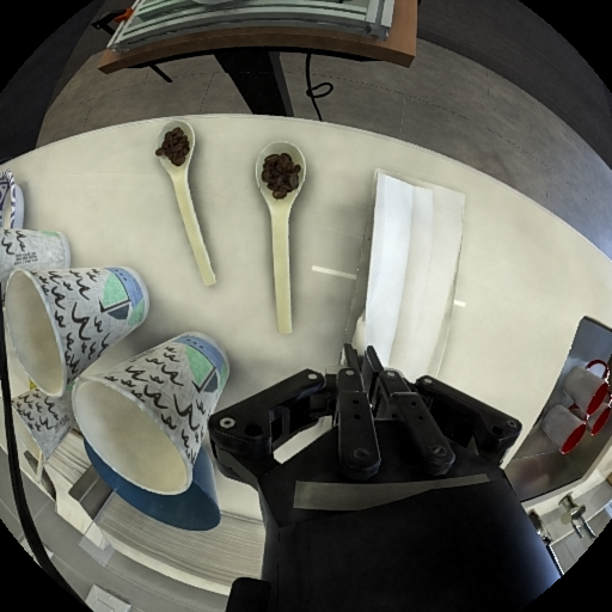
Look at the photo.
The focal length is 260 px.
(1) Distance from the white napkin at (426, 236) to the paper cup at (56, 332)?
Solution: around 250 mm
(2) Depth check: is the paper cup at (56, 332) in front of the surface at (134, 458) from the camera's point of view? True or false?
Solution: true
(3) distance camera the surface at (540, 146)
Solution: around 792 mm
